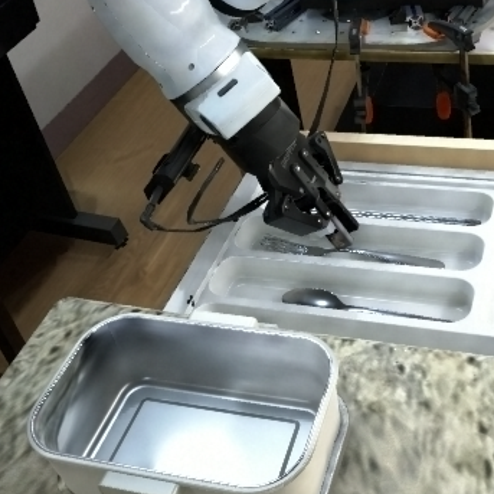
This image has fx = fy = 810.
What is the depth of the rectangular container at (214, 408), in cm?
52.4
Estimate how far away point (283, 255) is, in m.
0.828
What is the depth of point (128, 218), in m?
2.209
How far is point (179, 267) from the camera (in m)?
2.024
